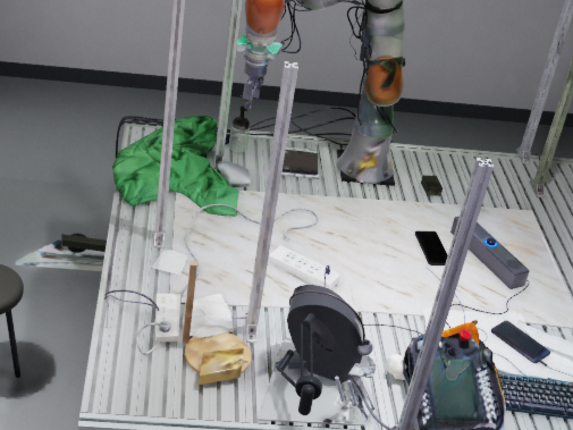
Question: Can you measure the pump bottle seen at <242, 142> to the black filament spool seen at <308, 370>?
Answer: 1.11 metres

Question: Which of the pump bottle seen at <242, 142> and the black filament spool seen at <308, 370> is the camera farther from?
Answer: the pump bottle

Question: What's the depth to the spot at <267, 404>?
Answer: 2.53 metres

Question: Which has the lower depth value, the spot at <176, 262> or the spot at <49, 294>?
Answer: the spot at <176, 262>

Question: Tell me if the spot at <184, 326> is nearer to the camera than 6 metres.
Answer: yes

